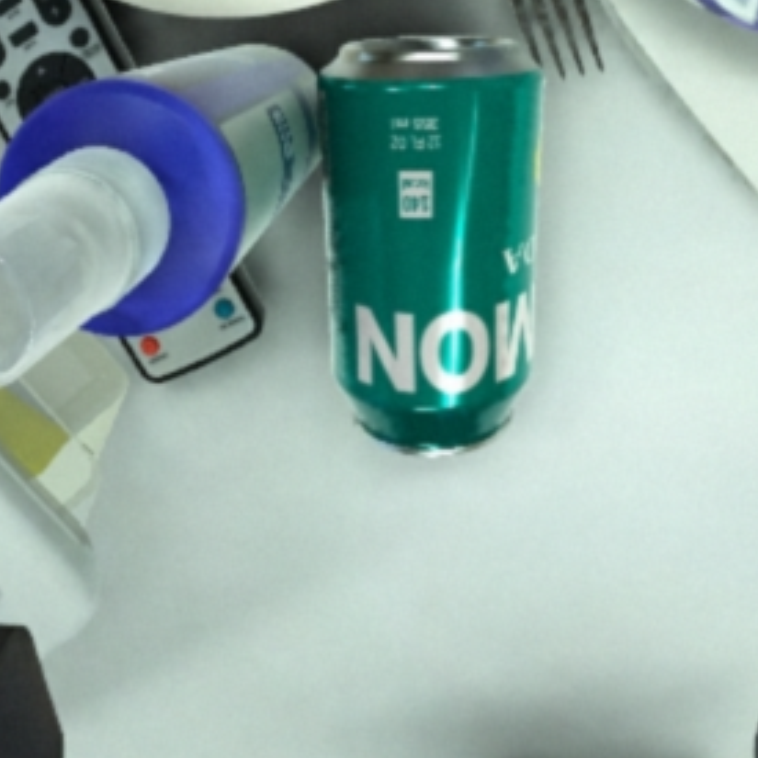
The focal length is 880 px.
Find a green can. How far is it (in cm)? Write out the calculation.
Location: (406, 359)
Opposite edges: (325, 246), (534, 246)
Apparent size = 534 - 325 = 209 px
Actual size ≈ 6.0 cm
Depth = focal length × actual size / apparent size = 880 × 6.0 / 209 = 25.3 cm
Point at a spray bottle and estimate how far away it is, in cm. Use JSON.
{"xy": [147, 141], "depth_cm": 14.1}
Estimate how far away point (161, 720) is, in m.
0.41
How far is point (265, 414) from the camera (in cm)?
32.6
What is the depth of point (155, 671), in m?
0.40
